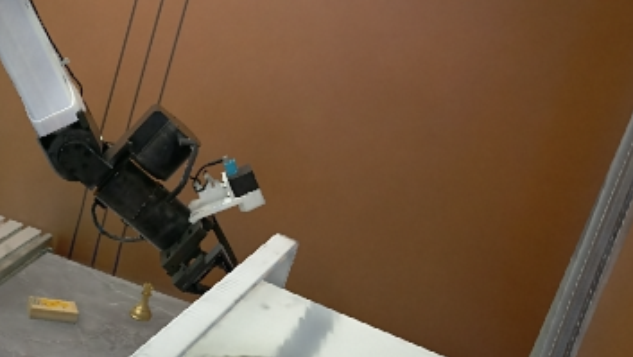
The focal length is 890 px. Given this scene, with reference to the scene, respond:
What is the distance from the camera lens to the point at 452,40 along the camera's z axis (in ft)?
3.85

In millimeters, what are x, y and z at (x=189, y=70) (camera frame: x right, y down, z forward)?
(-178, -151, 1229)

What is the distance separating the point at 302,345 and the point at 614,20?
92.2cm

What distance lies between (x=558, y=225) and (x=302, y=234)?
1.134ft

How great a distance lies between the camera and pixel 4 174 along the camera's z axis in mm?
1294

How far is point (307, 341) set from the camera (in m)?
0.38

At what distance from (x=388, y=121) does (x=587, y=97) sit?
0.842ft

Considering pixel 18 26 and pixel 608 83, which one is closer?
pixel 18 26

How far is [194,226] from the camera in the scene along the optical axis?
1.01 metres

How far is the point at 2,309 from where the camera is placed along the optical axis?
3.380ft

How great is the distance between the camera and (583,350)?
1.21 meters

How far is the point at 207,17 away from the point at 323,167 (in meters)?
0.26

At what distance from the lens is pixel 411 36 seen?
117.8cm

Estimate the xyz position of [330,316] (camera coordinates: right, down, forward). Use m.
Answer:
(0.006, 0.063, 0.411)

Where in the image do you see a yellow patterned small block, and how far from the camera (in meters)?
(36, 313), 1.028 meters

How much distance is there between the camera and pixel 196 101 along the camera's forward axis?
123.6 cm
